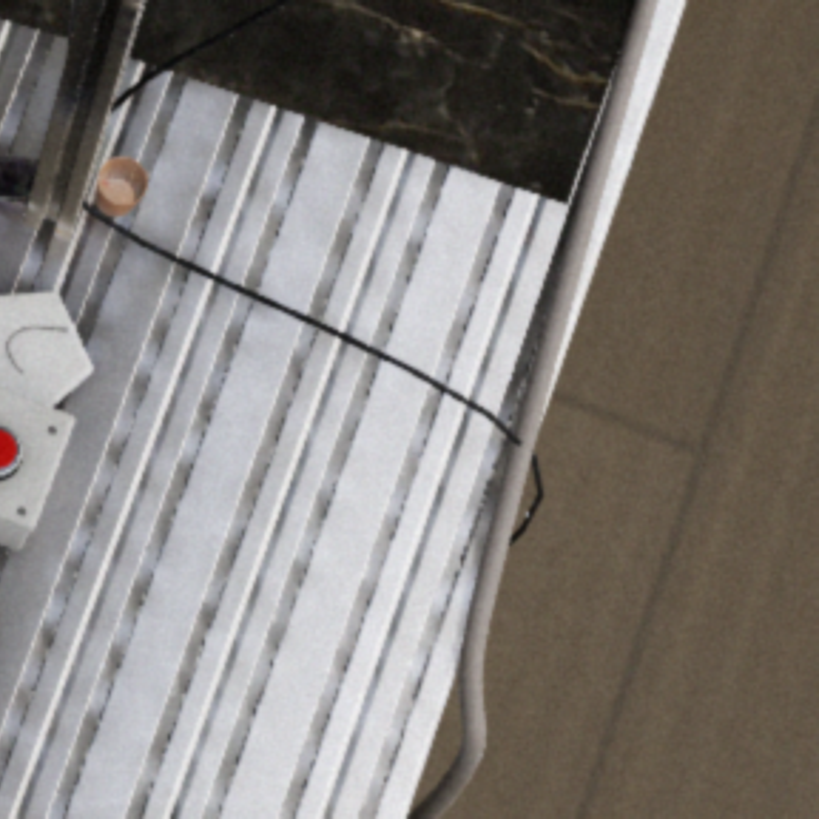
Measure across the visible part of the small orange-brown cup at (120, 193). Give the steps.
Actual size ≈ 3.4 cm
Edge pixels: (120, 157), (120, 215)
Size in the image = 215 - 157 = 58 px
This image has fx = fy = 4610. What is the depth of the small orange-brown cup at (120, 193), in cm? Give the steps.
Distance from the camera = focal length · actual size / size in the image = 4610 · 3.4 / 58 = 270.2 cm
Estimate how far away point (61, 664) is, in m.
2.574
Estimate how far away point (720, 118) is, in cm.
352.0
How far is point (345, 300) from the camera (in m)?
2.650
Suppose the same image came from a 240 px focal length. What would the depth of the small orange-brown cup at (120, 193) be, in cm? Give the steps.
Distance from the camera = focal length · actual size / size in the image = 240 · 3.4 / 58 = 14.1 cm
